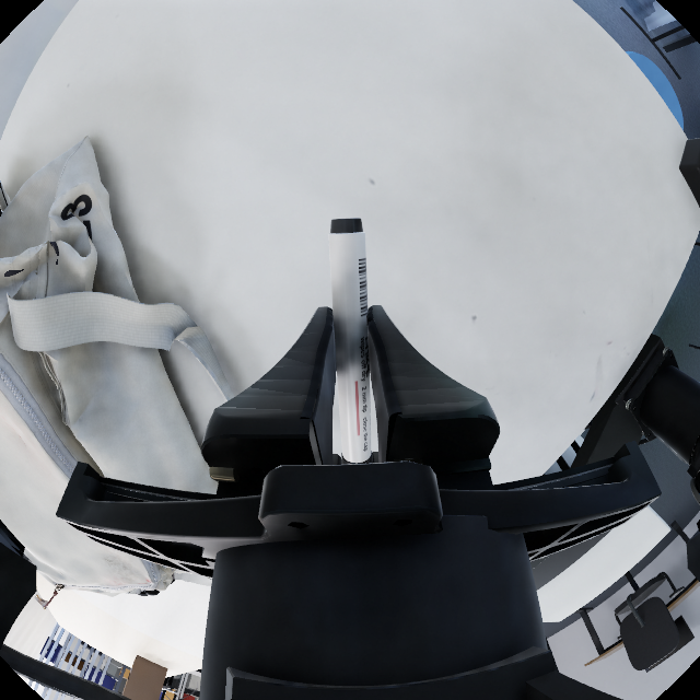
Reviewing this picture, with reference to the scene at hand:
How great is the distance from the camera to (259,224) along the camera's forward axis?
20.6 cm

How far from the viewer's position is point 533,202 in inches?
7.79

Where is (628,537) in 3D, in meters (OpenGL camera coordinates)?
(0.560, -0.377, -0.389)

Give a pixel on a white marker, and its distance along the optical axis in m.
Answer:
(345, 304), 0.110 m

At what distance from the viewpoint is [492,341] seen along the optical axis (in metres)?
0.23

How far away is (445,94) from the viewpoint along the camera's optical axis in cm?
17.2

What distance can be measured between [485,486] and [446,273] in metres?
0.18

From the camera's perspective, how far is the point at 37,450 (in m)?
0.15

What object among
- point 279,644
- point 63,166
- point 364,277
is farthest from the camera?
point 63,166

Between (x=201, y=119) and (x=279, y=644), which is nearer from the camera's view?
(x=279, y=644)

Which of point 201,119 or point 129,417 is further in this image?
point 129,417

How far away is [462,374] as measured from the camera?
244mm

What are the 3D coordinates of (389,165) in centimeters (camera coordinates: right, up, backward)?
(2.7, 12.6, -19.3)

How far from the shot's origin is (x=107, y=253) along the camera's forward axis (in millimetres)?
183

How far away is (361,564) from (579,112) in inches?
12.82

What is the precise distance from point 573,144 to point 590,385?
0.723 ft

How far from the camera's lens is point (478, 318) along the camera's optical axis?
229mm
